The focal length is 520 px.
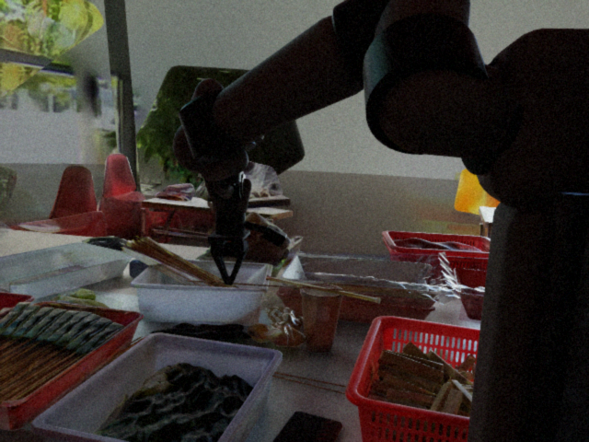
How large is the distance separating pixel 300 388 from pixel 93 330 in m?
0.412

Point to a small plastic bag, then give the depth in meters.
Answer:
(284,331), 1.038 meters

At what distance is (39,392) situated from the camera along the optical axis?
760 mm

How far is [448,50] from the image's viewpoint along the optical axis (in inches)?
14.40

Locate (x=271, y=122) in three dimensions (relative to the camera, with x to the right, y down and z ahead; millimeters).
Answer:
(-24, -105, 550)

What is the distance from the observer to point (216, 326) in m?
1.151

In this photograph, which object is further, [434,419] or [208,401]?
[208,401]

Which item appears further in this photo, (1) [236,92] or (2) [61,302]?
(2) [61,302]

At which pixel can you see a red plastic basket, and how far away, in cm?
[378,331], 95.5 cm

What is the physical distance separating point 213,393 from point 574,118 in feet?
2.107

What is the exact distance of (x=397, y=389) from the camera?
2.575 feet

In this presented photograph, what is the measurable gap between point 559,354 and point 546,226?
8.9 centimetres

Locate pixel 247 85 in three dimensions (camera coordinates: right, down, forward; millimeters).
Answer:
(-49, -141, 537)

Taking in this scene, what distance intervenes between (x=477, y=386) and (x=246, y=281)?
98.1 cm

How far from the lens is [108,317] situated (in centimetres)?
109.7

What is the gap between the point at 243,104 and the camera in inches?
21.36

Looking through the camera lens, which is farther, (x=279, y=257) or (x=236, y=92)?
(x=279, y=257)

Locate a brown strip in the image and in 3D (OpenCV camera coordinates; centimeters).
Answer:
[385,370], at (14.4, 23.7, 81.9)

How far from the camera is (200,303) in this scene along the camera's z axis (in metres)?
1.184

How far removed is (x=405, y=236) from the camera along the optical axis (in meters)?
1.801
